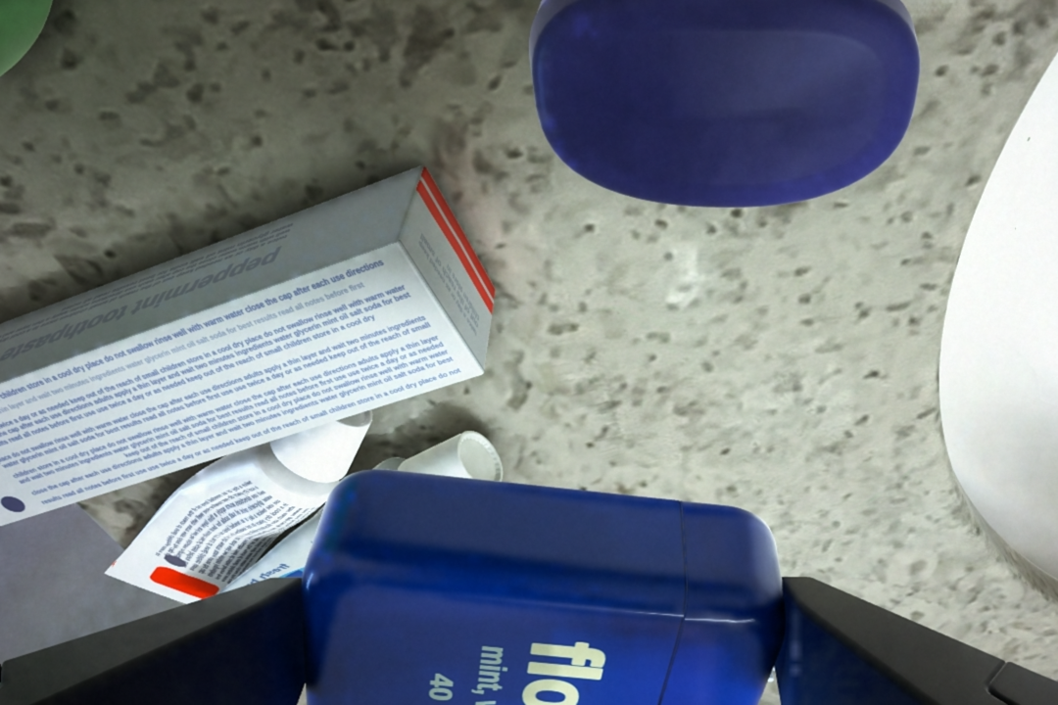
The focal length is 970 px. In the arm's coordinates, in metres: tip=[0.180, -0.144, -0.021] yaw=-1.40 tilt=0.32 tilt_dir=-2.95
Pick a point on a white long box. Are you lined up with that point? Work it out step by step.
White long box: pixel (158, 408)
Spot straight below the gripper: (562, 561)
Gap right in the image ≈ -0.090 m
Gap up in the image ≈ -0.041 m (as if seen from straight overhead; perspective puts the point's pixel above the landing spot)
Image right, in the arm's axes = (cos(yaw), sin(yaw)) = (cos(-1.40), sin(-1.40)) = (0.170, -0.985)
Image up, in the arm's axes = (-sin(yaw), cos(yaw)) = (0.985, 0.170)
Move = gap right × image right + gap up × image up = -0.090 × (0.170, -0.985) + (-0.041) × (0.985, 0.170) = (-0.056, 0.082) m
New position = tip + move = (0.180, -0.144) + (-0.056, 0.082) = (0.124, -0.062) m
Distance to move = √((-0.056)² + 0.082²) = 0.099 m
Lined up (within 0.02 m)? 0.099 ≥ 0.02, so no
